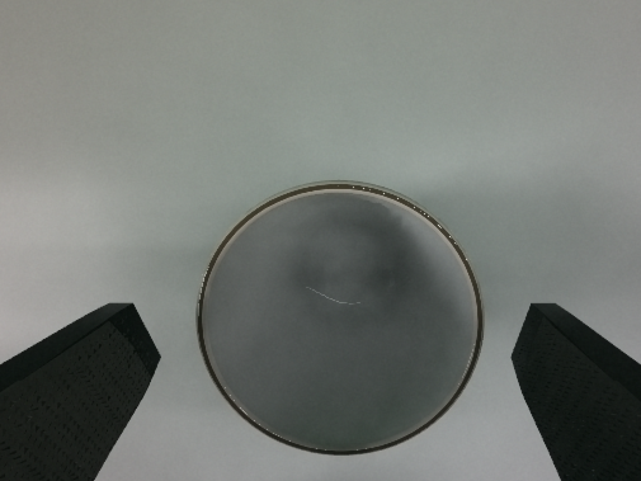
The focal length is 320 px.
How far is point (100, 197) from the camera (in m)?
0.149
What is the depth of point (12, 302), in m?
0.157
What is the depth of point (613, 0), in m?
0.135
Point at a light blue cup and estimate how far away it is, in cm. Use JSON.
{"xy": [301, 306], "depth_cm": 14.2}
